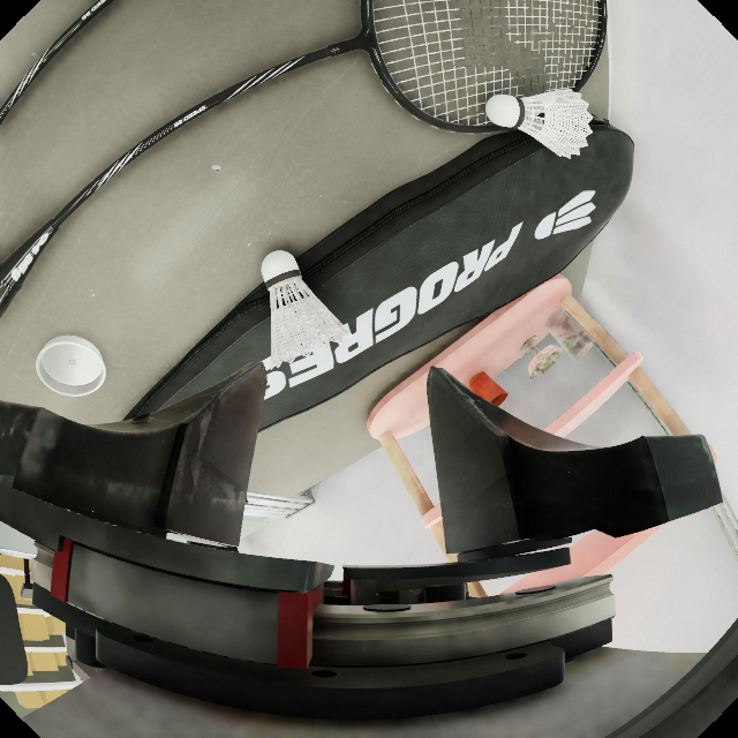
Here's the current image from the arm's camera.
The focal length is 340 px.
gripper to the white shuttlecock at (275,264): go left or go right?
Left
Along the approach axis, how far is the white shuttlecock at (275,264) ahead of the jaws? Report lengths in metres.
0.105m
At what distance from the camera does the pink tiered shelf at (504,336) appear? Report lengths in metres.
0.480m
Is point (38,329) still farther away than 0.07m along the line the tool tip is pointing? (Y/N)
N
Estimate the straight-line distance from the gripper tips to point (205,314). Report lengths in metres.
0.171m
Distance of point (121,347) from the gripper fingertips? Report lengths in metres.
0.215m
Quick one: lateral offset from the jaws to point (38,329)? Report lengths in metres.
Left by 0.244m
